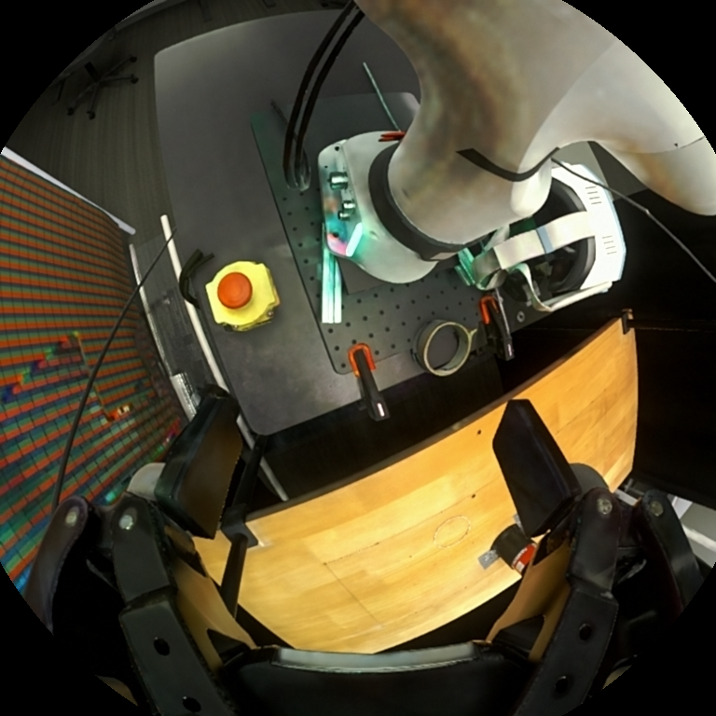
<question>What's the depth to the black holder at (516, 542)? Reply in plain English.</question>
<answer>From where the picture was taken, the black holder at (516, 542) is about 454 millimeters away.</answer>
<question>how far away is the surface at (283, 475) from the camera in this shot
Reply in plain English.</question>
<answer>In camera coordinates, the surface at (283, 475) has a depth of 1252 millimeters.</answer>
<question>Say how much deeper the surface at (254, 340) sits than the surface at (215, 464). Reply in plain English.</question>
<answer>Subtracting the depth of the surface at (215, 464) from that of the surface at (254, 340) gives 305 millimeters.</answer>
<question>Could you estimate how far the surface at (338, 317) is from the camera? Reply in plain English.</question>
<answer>Relative to the camera, the surface at (338, 317) sits at a depth of 356 millimeters.</answer>
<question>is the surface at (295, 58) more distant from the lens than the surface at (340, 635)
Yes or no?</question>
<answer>No</answer>
